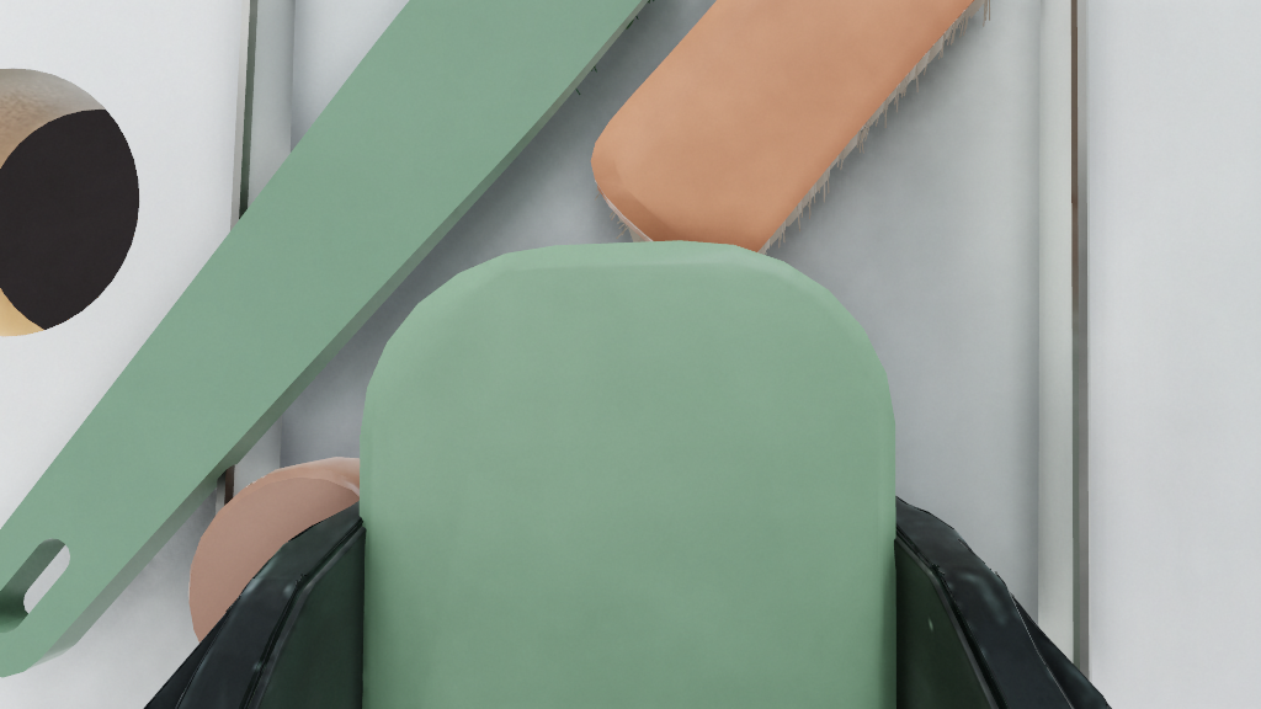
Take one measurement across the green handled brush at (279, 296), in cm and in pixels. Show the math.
True span: about 2.8 cm
Opposite edges: (221, 243), (338, 350)
Span in pixels = sqrt((338 - 221)^2 + (350 - 243)^2) = 159 px
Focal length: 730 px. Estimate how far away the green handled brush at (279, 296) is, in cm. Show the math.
Distance = focal length * true span / span in pixels = 730 * 2.8 / 159 = 12.9 cm
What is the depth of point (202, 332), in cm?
13.2
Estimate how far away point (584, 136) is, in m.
0.153
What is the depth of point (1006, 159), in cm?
14.9
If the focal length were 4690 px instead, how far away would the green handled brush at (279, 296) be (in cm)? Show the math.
Distance = focal length * true span / span in pixels = 4690 * 2.8 / 159 = 82.6 cm
